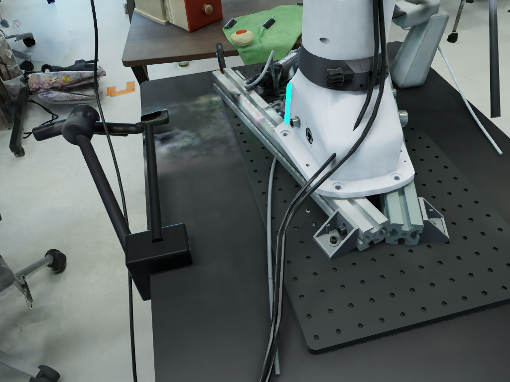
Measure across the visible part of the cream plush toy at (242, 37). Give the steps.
Physical size: about 5.6 cm
Edges: (230, 37), (253, 37)
Size in the image = 253 - 230 = 23 px
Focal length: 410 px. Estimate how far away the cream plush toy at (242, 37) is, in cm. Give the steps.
Distance from the camera = focal length * physical size / size in the image = 410 * 5.6 / 23 = 99.8 cm
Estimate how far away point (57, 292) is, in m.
1.374
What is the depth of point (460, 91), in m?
0.750
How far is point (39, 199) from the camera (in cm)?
170.5
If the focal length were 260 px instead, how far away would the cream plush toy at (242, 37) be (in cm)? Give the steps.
Distance from the camera = focal length * physical size / size in the image = 260 * 5.6 / 23 = 63.3 cm
